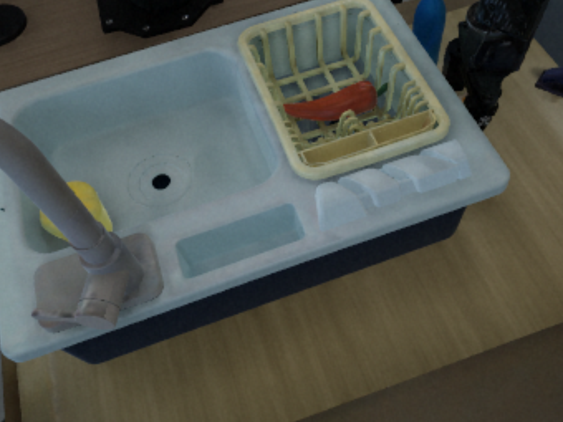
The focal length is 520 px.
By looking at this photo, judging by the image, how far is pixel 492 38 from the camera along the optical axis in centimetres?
42.3

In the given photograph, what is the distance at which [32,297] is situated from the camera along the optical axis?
14.90 inches

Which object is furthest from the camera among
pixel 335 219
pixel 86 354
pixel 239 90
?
pixel 239 90

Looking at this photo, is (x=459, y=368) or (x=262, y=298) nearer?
(x=459, y=368)

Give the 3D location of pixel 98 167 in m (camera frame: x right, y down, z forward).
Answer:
(-0.173, -0.040, 0.513)

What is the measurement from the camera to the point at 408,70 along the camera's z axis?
448 mm

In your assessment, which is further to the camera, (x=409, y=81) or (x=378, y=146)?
(x=409, y=81)

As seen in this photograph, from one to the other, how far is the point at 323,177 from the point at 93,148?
251 millimetres

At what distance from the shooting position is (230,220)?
1.292ft

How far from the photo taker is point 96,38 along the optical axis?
27.19 inches

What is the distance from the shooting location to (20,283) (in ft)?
1.26

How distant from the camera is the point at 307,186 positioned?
1.322 ft

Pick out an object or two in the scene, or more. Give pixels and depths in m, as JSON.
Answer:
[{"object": "red chili pepper", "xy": [333, 105], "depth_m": 0.475}, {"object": "gray faucet spout", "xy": [113, 277], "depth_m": 0.335}, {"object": "yellow dish rack", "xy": [353, 156], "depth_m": 0.404}, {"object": "blue bottle", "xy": [433, 17], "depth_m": 0.507}]

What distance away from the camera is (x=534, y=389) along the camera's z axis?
30.7 cm

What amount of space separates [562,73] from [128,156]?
0.43 metres

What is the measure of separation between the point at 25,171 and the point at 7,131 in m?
0.02

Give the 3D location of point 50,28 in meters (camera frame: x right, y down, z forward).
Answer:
(-0.297, -0.234, 0.711)

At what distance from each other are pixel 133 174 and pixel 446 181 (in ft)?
0.94
